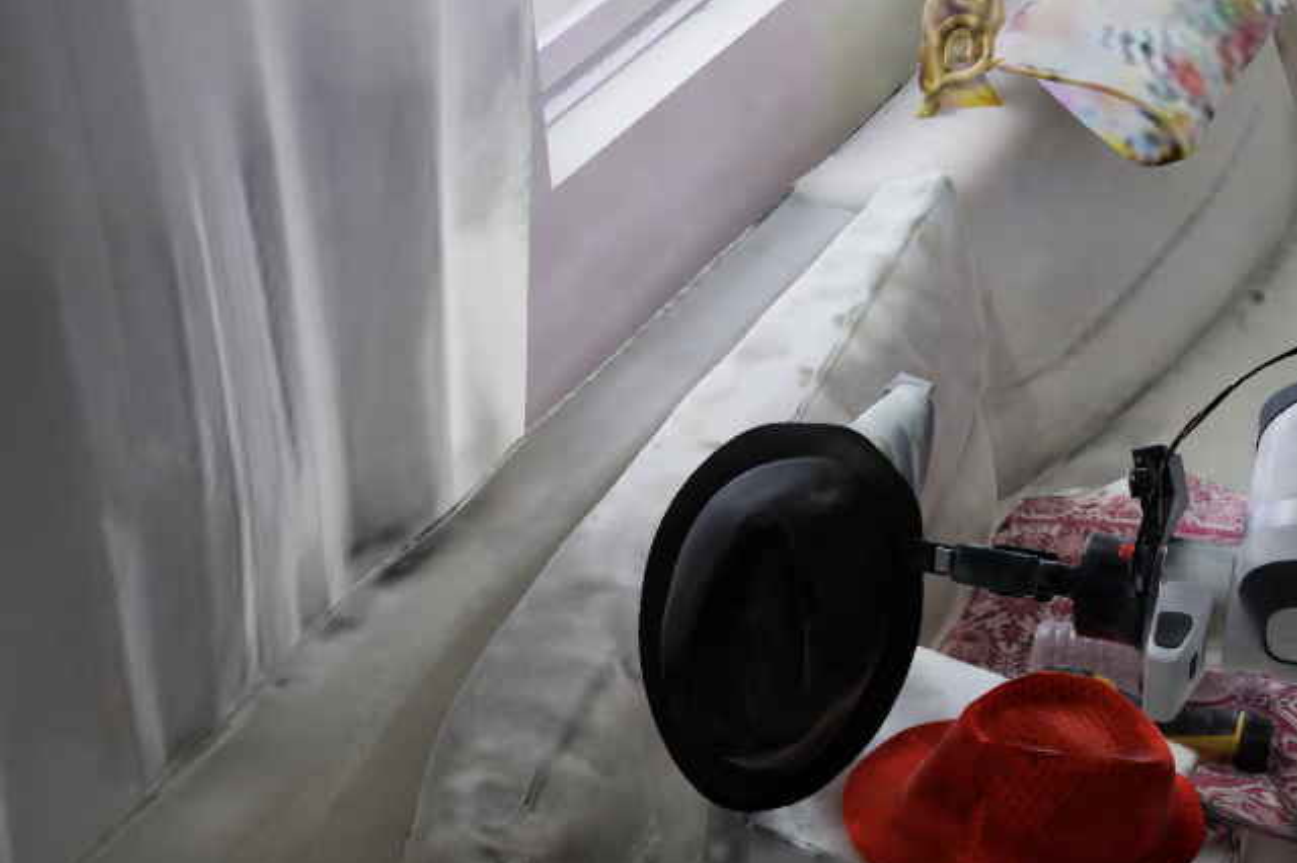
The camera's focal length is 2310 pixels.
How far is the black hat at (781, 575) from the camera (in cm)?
162.8
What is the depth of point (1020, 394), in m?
2.45
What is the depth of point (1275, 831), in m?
1.91
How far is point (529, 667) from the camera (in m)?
1.72
